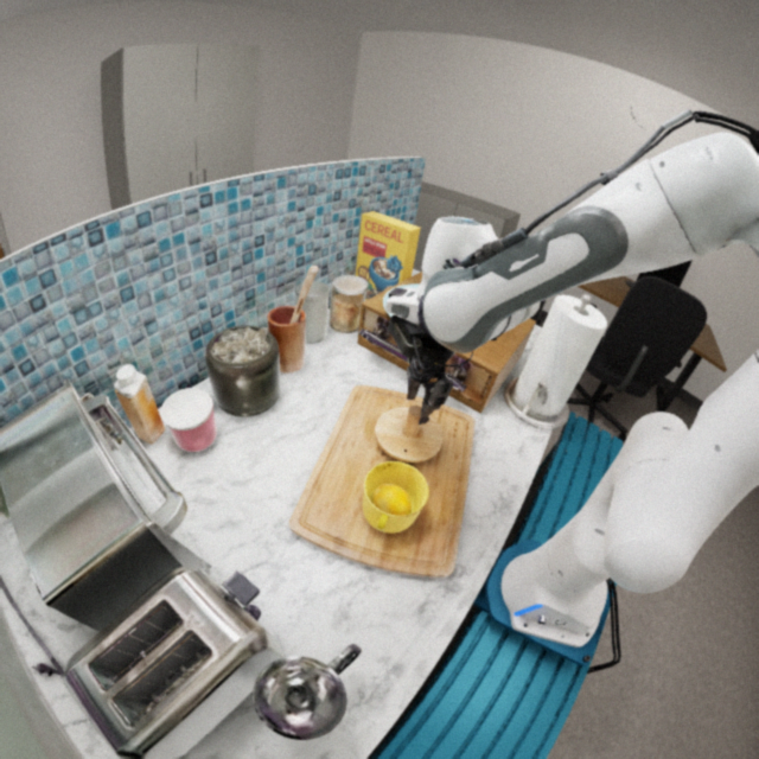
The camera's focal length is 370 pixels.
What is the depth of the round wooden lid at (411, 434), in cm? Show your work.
Actual span ≈ 14.4 cm
Edges: (374, 434), (442, 434)
Span in pixels = 442 − 374 = 68 px
Distance from the camera = focal length × actual span ÷ span in pixels = 370 × 14.4 ÷ 68 = 78.4 cm
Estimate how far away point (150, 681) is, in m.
0.271
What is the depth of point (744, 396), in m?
0.218
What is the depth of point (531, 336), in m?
1.213
